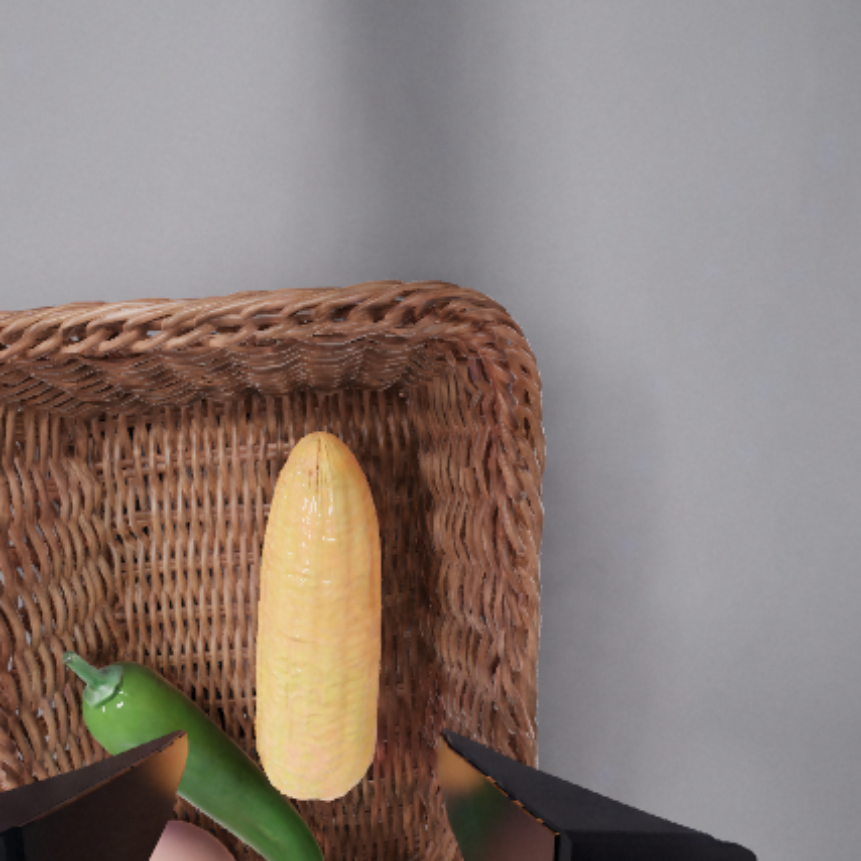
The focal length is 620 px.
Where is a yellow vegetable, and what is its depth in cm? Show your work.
Position in the image: (307, 537)
Edge pixels: (315, 798), (323, 431)
Span in pixels = √((323 − 315)² + (798 − 431)²) = 367 px
Real span ≈ 12.8 cm
Distance from the camera = focal length × real span ÷ span in pixels = 620 × 12.8 ÷ 367 = 21.6 cm
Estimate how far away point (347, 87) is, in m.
0.219
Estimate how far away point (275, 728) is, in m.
0.217
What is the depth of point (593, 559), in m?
0.264
